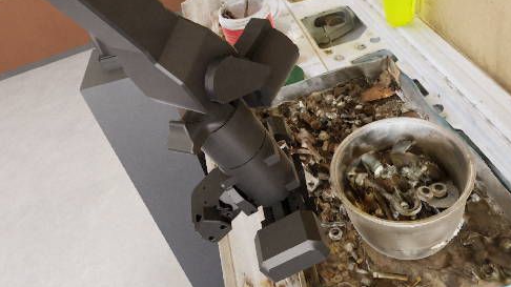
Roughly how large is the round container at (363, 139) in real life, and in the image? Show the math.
True size ≈ 13.4 cm
Opposite edges: (331, 159), (464, 208)
Size in the image = sqrt((464 - 331)^2 + (208 - 159)^2) = 142 px
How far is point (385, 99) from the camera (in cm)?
69.4
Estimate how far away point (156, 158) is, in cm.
85.5
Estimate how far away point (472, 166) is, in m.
0.427
